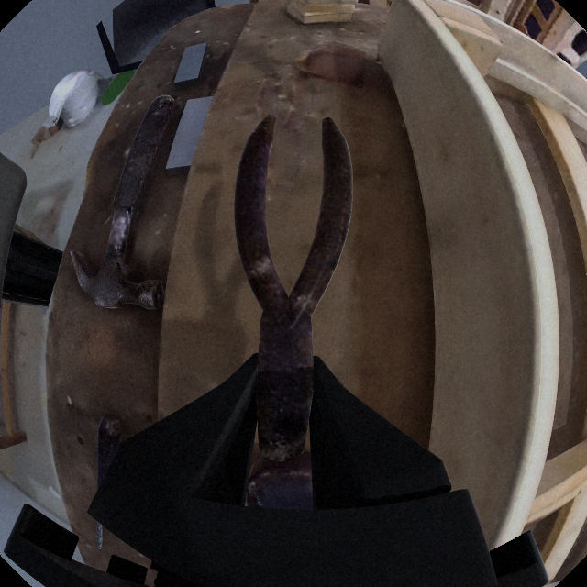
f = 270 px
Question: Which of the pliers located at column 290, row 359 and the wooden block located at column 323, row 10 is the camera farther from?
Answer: wooden block

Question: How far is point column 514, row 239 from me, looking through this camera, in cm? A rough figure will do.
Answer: 10

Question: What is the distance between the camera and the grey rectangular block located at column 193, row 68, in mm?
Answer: 266

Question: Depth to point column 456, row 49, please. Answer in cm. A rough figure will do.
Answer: 11

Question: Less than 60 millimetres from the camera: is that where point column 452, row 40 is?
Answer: no

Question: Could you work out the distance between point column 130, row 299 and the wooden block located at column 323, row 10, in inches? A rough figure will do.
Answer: 18

